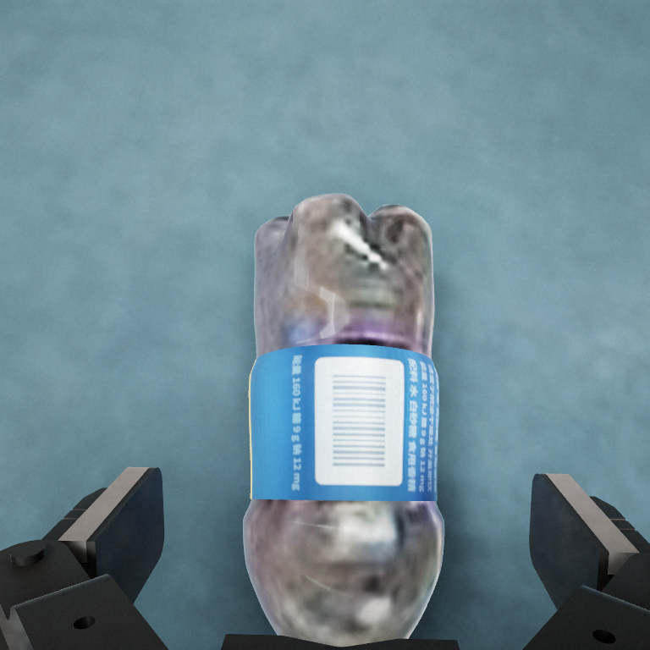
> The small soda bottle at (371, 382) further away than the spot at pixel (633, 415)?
No.
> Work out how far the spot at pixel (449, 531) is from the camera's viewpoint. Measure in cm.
Approximately 20.4 centimetres.
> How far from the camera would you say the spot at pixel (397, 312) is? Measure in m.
Approximately 0.170 metres.
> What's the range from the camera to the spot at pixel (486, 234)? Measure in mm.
Approximately 234 millimetres.
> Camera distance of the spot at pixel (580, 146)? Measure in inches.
Approximately 9.6 inches.
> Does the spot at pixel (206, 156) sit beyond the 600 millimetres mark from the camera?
No.
